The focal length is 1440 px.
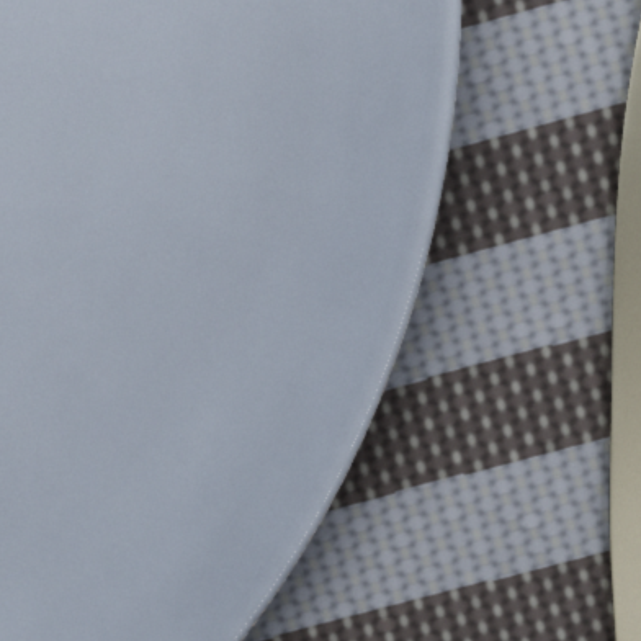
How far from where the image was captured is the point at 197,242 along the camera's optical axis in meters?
0.145

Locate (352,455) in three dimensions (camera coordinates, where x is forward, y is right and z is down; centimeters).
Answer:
(13.6, 0.3, 1.3)

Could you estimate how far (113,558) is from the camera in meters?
0.144

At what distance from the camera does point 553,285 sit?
15.4 cm

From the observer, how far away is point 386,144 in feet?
0.449

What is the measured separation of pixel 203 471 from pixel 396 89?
0.041 metres

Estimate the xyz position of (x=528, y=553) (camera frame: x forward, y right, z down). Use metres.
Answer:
(0.156, 0.022, 0.025)

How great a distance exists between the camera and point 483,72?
152mm

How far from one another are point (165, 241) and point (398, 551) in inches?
1.65

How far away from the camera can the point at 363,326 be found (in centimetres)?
13.7

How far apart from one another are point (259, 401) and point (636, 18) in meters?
0.056

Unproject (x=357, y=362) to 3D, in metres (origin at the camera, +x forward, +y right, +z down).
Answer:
(0.136, 0.003, 0.004)

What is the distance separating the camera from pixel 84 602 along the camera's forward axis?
0.471 ft

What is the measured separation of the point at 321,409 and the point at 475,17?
0.149 feet

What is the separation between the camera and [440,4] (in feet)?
0.438

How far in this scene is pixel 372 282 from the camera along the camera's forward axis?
137mm

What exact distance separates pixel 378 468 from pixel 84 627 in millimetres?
35
